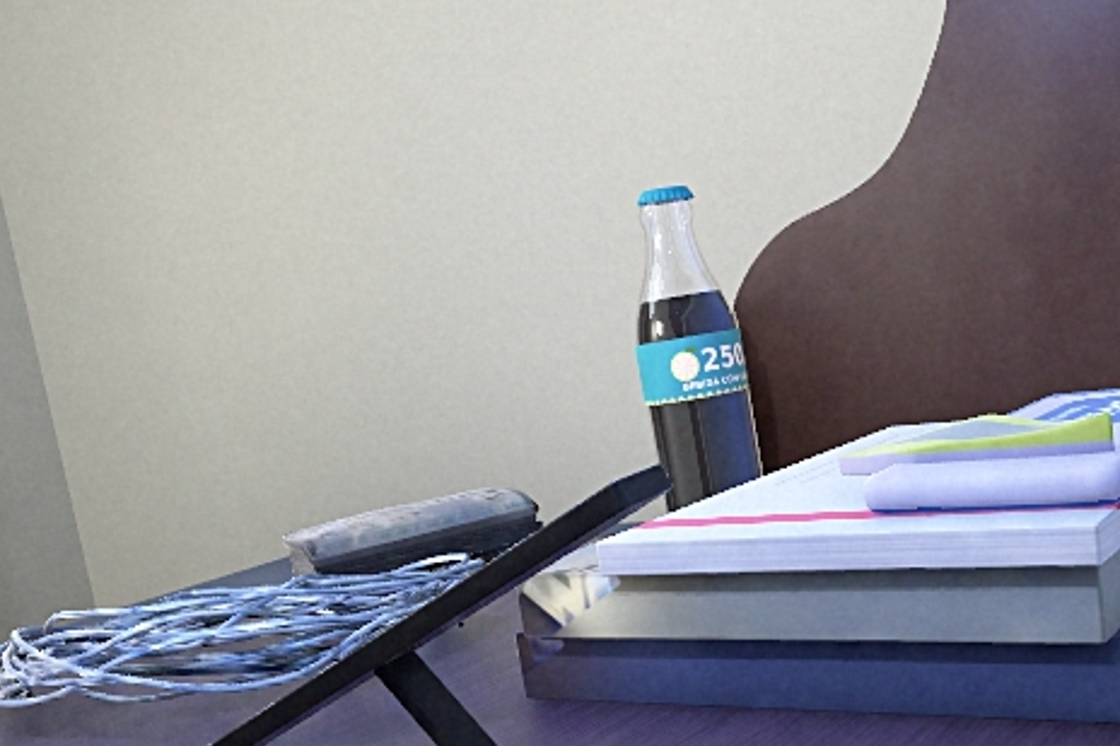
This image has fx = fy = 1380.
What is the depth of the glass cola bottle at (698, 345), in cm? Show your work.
Actual size ~ 5.3 cm
Edges: (637, 356), (740, 338)
Size in the image = sqrt((740 - 637)**2 + (356 - 338)**2) = 105 px
Depth = focal length * actual size / size in the image = 1380 * 5.3 / 105 = 69.7 cm
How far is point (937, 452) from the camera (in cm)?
44.5
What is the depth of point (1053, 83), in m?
0.64
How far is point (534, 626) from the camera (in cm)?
49.9
